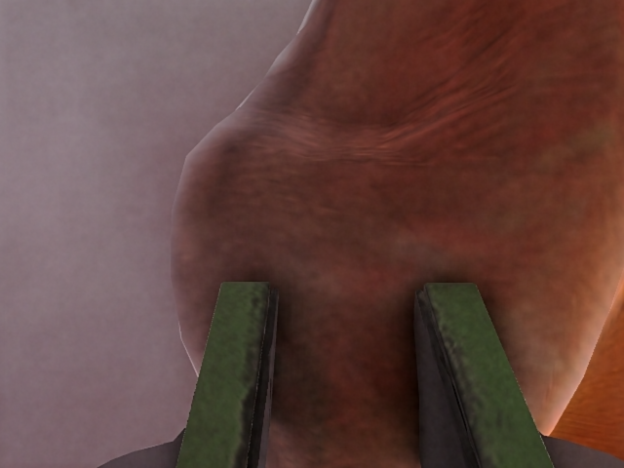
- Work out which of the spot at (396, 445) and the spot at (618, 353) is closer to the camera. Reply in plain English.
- When the spot at (396, 445) and the spot at (618, 353) are compared by distance to the camera, the closer is the spot at (396, 445).
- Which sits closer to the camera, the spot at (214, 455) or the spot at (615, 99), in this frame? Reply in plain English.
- In the comparison between the spot at (214, 455) and the spot at (615, 99), the closer to the camera is the spot at (214, 455).
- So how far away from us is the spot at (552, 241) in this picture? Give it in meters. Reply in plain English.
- Relative to the camera, the spot at (552, 241) sits at a depth of 0.076 metres.
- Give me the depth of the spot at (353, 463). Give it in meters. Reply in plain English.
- As far as I can tell, the spot at (353, 463) is 0.077 metres from the camera.
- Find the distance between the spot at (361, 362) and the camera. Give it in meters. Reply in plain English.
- The range from the camera to the spot at (361, 362) is 0.077 metres.
